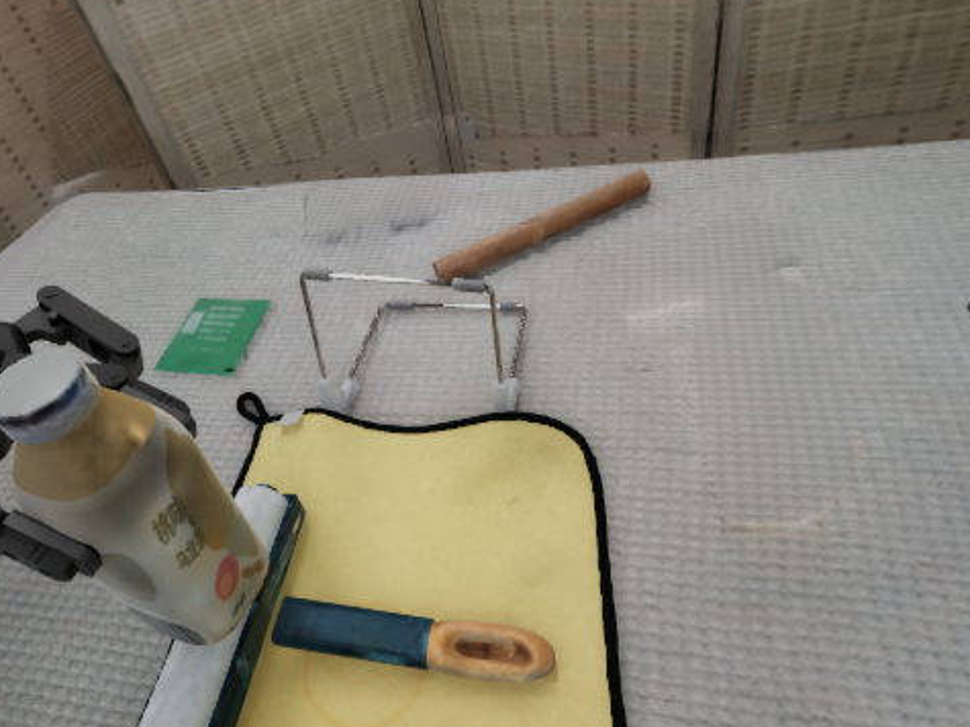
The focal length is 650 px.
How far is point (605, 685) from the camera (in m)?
0.354
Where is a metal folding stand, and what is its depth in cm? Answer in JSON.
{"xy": [344, 395], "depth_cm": 53.1}
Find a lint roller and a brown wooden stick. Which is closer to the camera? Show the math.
Lint roller: at (503, 652), depth ≈ 36.8 cm
Brown wooden stick: at (464, 262), depth ≈ 61.3 cm
Depths: 36.8 < 61.3
Closer: lint roller
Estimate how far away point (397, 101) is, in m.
1.111
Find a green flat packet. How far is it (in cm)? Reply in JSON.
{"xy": [223, 333], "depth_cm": 63.2}
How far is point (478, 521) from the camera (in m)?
0.439
